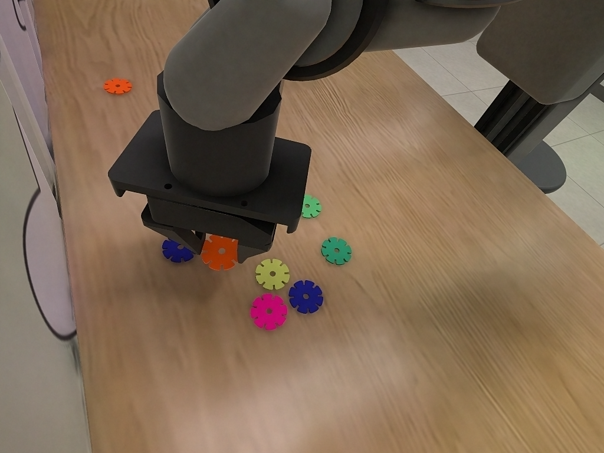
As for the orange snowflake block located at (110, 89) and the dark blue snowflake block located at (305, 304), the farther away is the orange snowflake block.
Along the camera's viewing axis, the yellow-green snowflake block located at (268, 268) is 30.9 cm out.
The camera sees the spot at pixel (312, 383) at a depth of 26.1 cm.
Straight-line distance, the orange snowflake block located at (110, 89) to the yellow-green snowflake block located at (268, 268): 32.1 cm.
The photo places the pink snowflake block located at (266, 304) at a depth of 28.9 cm.
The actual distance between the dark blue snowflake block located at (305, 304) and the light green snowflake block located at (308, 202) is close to 12.2 cm.
